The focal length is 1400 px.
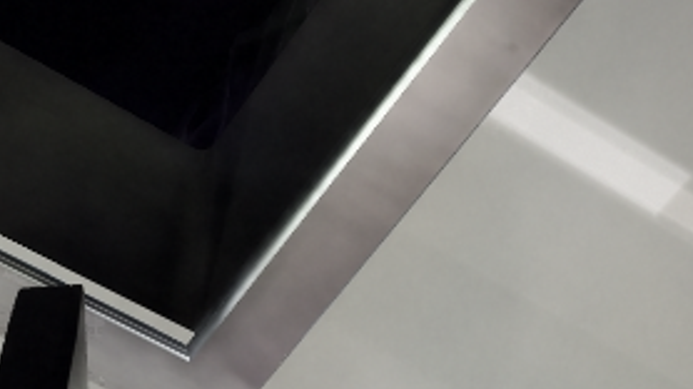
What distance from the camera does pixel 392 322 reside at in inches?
11.19

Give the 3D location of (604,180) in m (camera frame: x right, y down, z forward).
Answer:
(0.049, -0.003, 0.267)

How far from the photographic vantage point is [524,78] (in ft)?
0.838

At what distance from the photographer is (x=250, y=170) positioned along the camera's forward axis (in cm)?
31.0

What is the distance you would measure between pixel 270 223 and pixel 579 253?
0.061m

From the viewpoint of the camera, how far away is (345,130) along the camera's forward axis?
0.267m

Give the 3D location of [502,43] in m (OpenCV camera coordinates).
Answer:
(0.028, -0.027, 0.250)

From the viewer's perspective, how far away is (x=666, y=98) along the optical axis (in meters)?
0.258

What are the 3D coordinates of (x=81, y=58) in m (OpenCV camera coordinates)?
(-0.114, -0.058, 0.597)

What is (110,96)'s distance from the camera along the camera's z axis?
2.038 ft

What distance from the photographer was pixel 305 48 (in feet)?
1.047

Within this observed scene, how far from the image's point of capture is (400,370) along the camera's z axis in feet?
0.954

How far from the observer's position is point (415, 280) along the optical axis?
27.9 centimetres
